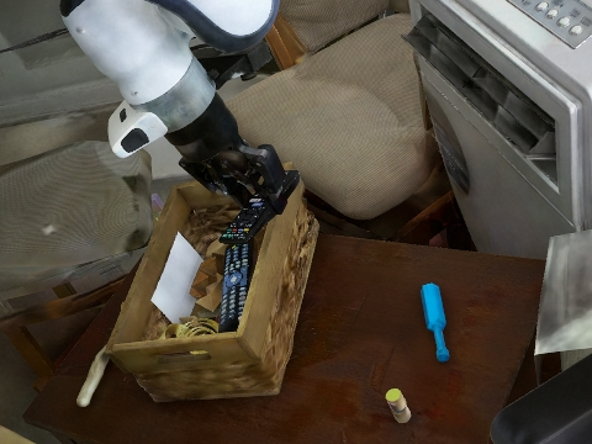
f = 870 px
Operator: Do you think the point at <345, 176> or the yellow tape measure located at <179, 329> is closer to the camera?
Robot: The yellow tape measure located at <179, 329>
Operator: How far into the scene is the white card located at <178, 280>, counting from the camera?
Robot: Approximately 1221 millimeters
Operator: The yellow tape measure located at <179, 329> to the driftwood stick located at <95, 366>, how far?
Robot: Approximately 156 millimeters
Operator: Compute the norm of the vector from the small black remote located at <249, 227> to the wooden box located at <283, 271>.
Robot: Approximately 118 millimeters
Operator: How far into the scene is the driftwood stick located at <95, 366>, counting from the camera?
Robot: Approximately 1225 millimeters
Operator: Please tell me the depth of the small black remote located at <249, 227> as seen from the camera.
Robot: Approximately 1028 millimeters
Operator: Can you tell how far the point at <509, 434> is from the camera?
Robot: Approximately 374 millimeters
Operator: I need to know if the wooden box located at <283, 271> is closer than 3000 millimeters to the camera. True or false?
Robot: True
